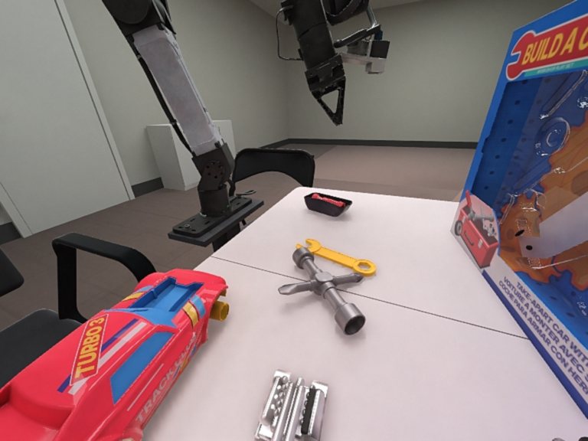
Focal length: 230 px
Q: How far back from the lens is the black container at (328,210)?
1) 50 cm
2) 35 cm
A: 1)
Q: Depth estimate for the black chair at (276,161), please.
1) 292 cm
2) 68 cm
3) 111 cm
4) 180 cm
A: 3)
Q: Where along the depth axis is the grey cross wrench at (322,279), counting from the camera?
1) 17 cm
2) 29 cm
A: 2)
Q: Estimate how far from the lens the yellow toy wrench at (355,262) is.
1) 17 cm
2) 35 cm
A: 2)
